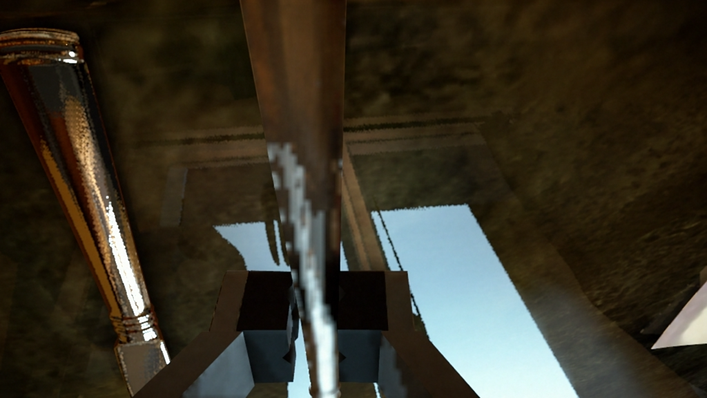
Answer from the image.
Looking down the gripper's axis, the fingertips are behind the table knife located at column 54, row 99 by thirty-six millimetres.
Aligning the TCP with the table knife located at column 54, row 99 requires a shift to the left.
